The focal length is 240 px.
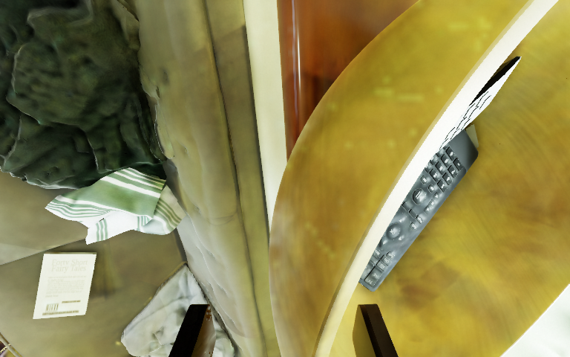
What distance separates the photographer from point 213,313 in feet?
3.021

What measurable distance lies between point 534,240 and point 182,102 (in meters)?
0.541

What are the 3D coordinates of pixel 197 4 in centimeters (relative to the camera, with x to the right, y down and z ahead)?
(-14.9, -29.3, 41.1)

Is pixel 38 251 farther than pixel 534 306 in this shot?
Yes

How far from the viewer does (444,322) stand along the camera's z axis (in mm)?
221

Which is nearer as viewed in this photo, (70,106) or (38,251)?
(70,106)

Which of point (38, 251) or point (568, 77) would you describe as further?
point (38, 251)

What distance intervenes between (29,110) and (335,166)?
67.8cm

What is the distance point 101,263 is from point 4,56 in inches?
25.13

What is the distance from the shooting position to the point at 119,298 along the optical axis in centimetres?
89.6

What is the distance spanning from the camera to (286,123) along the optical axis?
21.5 cm

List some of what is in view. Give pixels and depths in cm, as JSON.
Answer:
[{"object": "book", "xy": [70, 285], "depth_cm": 75.8}]

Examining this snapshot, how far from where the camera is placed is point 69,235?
2.412ft

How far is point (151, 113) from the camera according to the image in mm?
633

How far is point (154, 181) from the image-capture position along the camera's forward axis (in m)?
0.633

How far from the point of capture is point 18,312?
0.764 meters

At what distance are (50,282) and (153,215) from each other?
459 mm

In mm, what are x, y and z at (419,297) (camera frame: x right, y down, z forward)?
(129, 114, 234)
